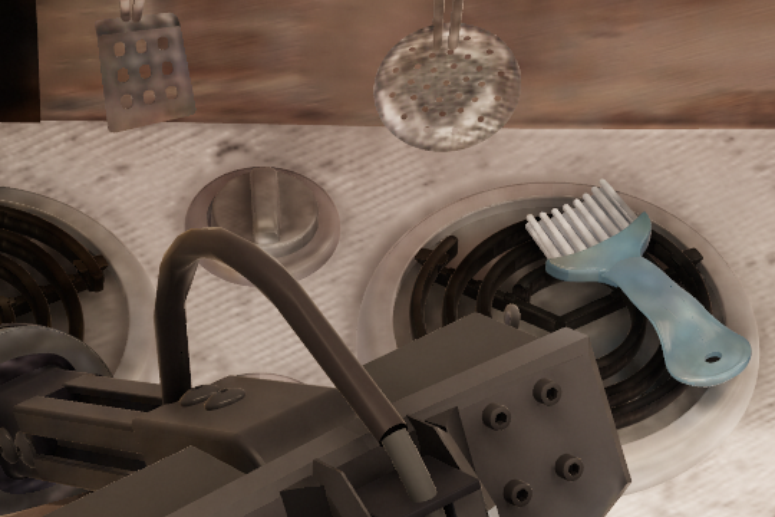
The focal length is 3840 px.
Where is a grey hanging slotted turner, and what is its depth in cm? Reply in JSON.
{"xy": [119, 119], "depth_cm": 128.9}
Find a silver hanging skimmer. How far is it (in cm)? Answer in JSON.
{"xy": [439, 129], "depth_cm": 128.9}
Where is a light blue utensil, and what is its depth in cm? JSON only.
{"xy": [587, 252], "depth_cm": 130.0}
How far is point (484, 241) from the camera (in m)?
1.31
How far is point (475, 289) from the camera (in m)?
1.30
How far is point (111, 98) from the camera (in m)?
1.28
